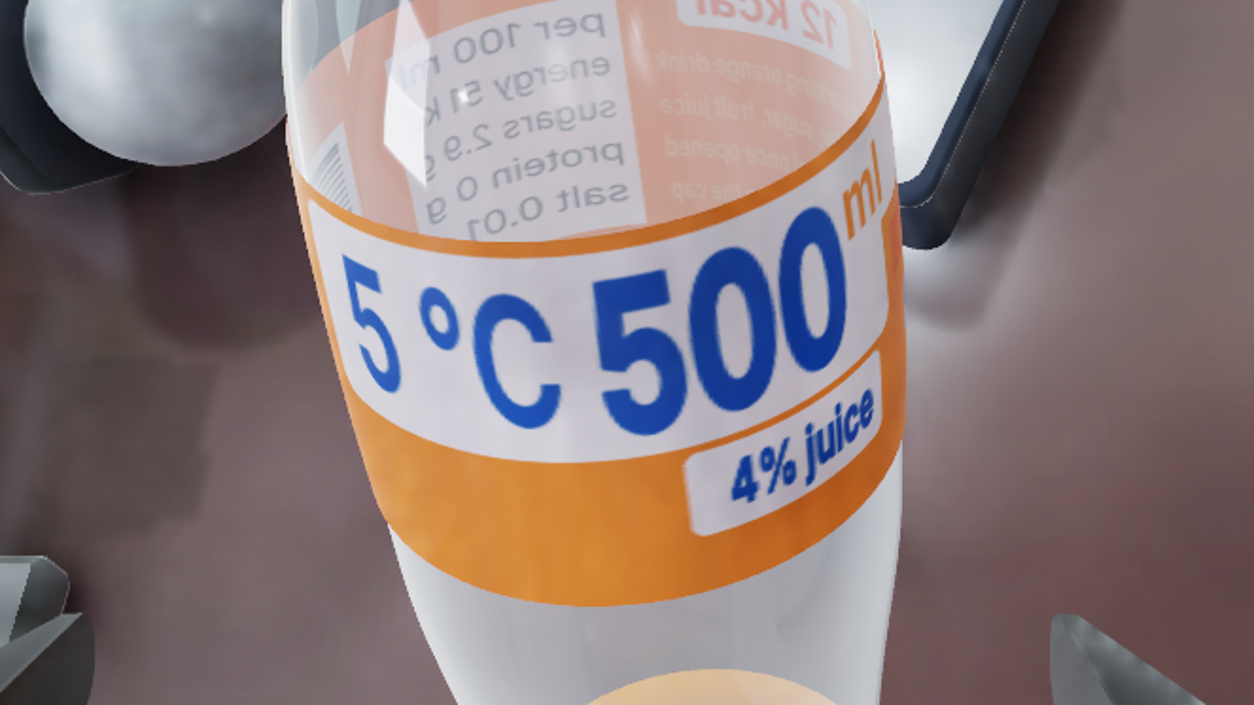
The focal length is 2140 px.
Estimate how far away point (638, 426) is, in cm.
21.1
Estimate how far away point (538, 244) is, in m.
0.20
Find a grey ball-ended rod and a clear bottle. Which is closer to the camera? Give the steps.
Grey ball-ended rod: at (184, 12), depth: about 40.8 cm
Clear bottle: at (668, 399), depth: about 21.0 cm
Comparison: 21.0 < 40.8
Answer: clear bottle
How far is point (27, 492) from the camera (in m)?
0.42
